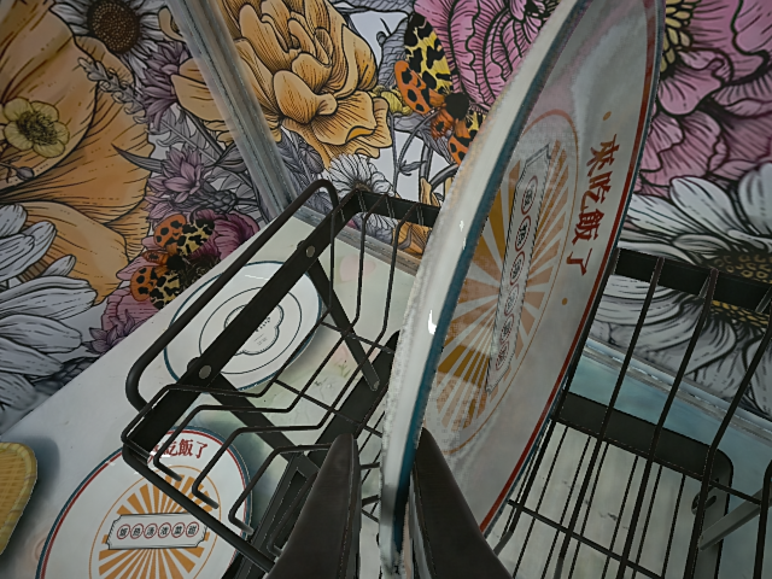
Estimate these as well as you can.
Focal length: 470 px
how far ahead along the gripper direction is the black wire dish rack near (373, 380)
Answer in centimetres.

Roughly 24.6 centimetres.

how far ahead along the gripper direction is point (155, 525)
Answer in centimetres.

Roughly 18.6 centimetres.

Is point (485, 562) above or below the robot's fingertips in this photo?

Point (485, 562) appears below the robot's fingertips in the photo.

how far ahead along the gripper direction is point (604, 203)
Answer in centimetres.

Roughly 13.6 centimetres.

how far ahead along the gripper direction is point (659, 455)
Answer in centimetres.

Roughly 16.9 centimetres.

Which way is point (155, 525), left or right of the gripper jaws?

Left, as far as I can tell.

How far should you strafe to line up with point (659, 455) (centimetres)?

It's 22.4 centimetres right.

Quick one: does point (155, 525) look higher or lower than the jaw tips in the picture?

In the picture, point (155, 525) appears lower than the jaw tips.

